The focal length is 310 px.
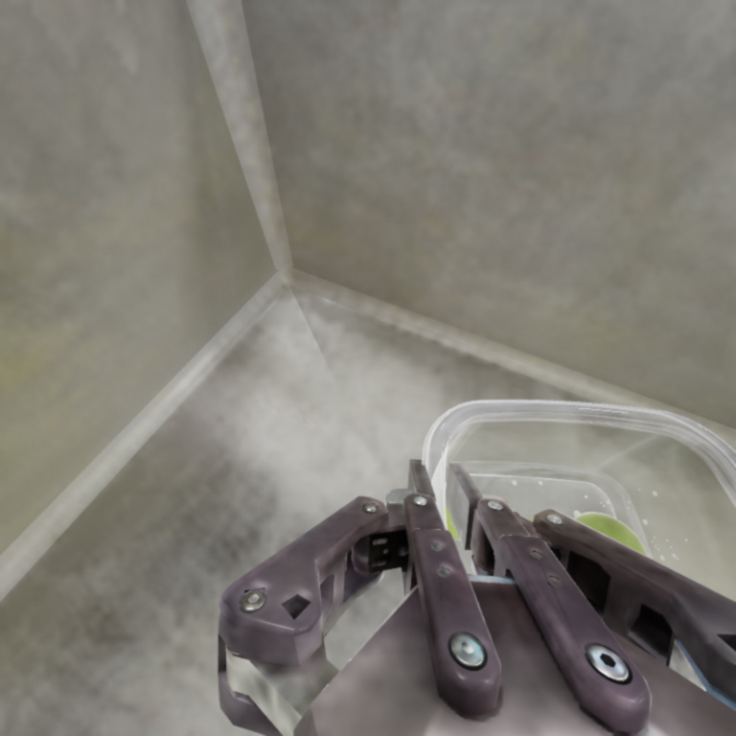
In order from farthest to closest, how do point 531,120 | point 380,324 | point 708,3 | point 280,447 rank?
point 380,324 → point 280,447 → point 531,120 → point 708,3

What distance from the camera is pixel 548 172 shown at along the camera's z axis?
0.164 metres

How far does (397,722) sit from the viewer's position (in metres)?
0.052

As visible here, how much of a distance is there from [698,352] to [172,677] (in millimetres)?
353

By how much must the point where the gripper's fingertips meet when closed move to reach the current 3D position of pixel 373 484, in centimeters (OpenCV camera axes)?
(-2.9, 2.5, 6.0)

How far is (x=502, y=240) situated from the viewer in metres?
0.199

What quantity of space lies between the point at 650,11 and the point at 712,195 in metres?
0.079

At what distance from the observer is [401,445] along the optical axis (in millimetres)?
234

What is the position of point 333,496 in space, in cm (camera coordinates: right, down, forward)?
(-2.3, 8.8, 21.4)

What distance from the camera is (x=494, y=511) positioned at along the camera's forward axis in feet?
0.365

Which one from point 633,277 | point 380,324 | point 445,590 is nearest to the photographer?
point 445,590

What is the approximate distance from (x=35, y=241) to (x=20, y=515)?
0.153m

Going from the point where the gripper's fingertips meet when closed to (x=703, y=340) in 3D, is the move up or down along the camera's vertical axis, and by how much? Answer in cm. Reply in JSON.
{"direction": "up", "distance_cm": 7.2}

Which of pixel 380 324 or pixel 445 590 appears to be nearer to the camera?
pixel 445 590

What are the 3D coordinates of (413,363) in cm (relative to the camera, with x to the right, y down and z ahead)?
(3.9, -0.4, 26.7)

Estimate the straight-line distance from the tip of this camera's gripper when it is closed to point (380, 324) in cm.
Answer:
16.1

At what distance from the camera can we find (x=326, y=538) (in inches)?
3.63

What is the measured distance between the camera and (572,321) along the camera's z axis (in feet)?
0.717

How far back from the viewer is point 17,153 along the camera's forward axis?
0.426ft

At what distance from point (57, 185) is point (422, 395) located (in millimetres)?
240

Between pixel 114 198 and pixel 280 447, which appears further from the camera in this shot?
pixel 280 447

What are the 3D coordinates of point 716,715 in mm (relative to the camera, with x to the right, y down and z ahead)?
(62, 62, 56)

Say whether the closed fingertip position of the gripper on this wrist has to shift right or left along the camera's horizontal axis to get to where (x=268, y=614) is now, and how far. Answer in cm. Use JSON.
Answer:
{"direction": "left", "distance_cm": 5.4}

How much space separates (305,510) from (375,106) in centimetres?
24.8

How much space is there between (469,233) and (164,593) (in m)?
0.287

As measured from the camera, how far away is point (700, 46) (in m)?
0.116

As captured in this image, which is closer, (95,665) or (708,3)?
(708,3)
